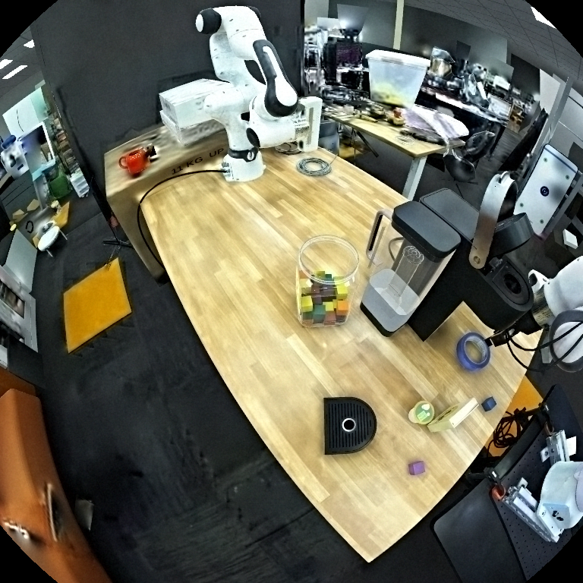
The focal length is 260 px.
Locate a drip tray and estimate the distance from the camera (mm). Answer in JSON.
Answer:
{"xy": [352, 423], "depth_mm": 461}

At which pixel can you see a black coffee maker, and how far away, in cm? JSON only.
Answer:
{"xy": [467, 278], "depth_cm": 39.0}

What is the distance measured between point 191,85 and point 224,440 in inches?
77.33

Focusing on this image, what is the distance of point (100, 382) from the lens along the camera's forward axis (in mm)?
1198

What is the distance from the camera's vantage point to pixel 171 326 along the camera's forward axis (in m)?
1.43

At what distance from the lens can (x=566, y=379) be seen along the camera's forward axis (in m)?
1.08

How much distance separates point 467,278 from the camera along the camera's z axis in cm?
38.9

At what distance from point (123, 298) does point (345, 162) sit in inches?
64.54

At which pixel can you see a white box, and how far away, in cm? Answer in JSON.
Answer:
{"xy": [445, 423], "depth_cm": 39.8}

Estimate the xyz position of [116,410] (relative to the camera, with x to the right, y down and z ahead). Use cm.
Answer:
(-99.3, 67.5, 111.7)

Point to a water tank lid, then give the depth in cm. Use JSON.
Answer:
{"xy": [423, 226], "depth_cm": 37.1}

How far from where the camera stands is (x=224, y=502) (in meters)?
0.89

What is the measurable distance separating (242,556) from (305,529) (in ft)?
1.12

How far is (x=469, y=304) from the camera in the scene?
1.337 feet

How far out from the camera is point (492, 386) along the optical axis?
49.9 centimetres

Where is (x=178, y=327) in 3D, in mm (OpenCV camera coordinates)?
(-678, 215, 1425)

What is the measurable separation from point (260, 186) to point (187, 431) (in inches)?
47.25

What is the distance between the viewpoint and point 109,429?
1.05m

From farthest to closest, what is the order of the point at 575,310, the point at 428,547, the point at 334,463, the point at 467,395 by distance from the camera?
the point at 428,547, the point at 467,395, the point at 334,463, the point at 575,310

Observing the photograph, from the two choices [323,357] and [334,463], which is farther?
[323,357]

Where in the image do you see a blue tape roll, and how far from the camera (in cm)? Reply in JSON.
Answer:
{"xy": [474, 336], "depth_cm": 55.7}

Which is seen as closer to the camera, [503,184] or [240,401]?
[503,184]
